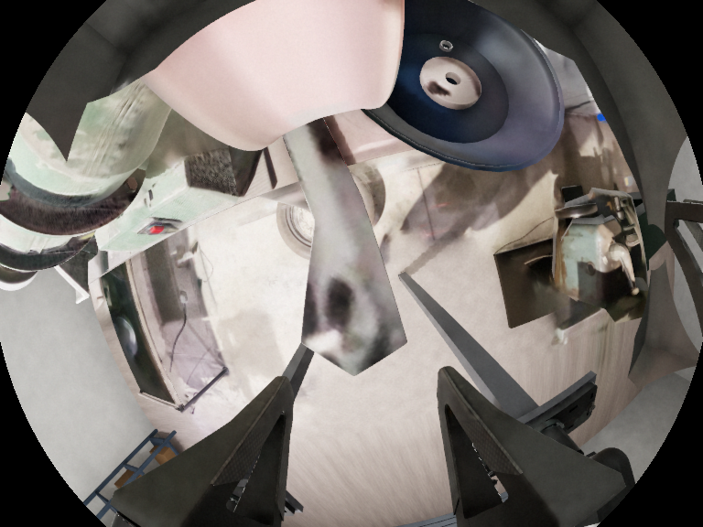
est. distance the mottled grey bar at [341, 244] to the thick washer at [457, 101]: 15 centimetres
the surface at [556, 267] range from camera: 82 centimetres
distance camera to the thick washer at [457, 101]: 16 centimetres
